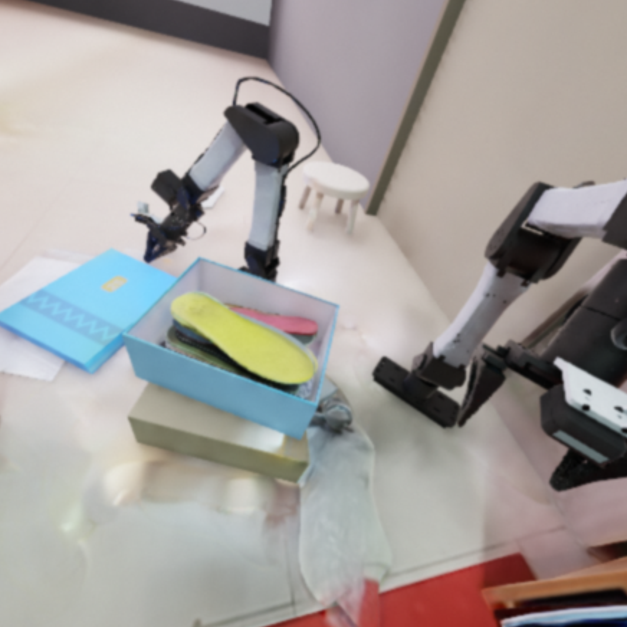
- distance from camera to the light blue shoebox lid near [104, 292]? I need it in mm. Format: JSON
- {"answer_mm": 675}
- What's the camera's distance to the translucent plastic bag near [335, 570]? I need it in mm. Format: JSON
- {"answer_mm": 441}
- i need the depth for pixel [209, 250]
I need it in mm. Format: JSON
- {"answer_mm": 921}
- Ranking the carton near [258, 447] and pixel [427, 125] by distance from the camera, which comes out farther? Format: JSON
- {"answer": "pixel [427, 125]"}
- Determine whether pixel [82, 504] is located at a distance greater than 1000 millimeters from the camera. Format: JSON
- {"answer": false}
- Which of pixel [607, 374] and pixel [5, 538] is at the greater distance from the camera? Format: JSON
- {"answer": "pixel [5, 538]"}
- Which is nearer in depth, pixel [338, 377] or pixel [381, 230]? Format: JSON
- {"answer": "pixel [338, 377]"}
